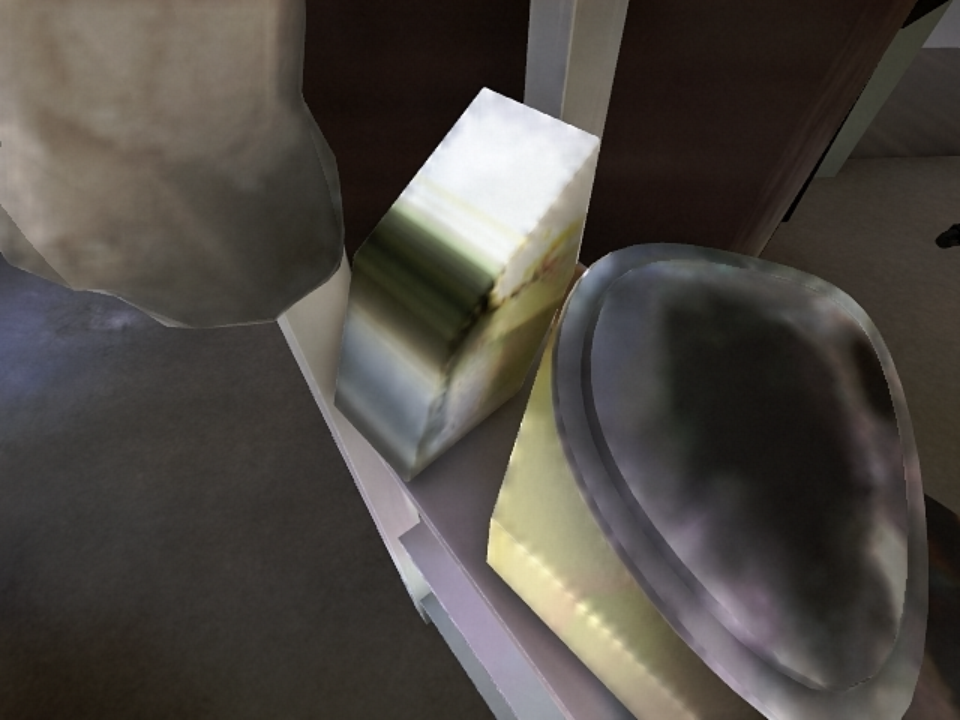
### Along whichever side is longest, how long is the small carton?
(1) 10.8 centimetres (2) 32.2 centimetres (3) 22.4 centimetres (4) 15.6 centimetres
(4)

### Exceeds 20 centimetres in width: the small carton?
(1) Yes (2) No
(2)

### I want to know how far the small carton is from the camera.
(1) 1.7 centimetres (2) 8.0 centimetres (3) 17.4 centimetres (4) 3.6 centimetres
(3)

